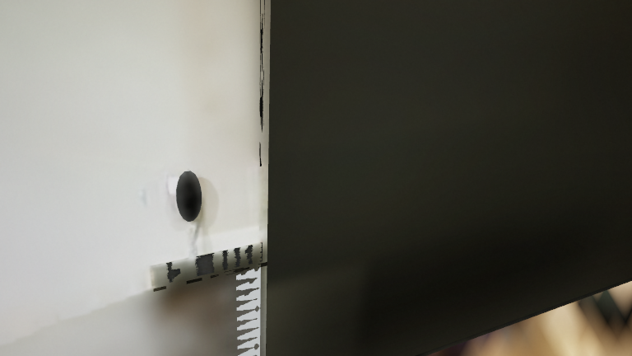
Tell me the distance from the viewpoint to the spot at (163,288). Measure in metres. Roughly is fine.
=> Approx. 2.0 m
Please tell me the depth of the spot at (266,264) as seen from the camera. Measure in metres. Roughly is fine.
=> Approx. 2.2 m
Judging from the image, how far is the spot at (163,288) from the spot at (266,264) in metres? Roughly is fine.
=> Approx. 0.4 m
